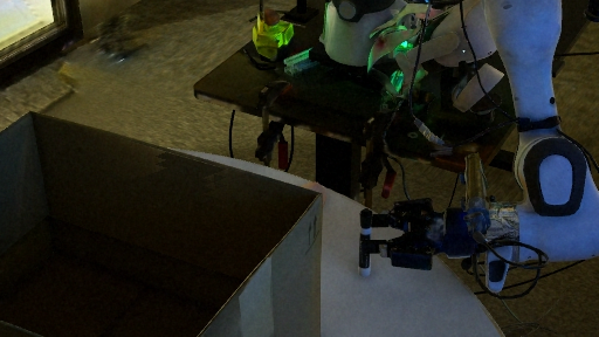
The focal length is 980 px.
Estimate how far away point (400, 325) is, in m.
1.395
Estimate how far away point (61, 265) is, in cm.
149.8
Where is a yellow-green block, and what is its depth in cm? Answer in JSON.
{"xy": [274, 35], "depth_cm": 197.6}
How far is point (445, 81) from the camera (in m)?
1.722
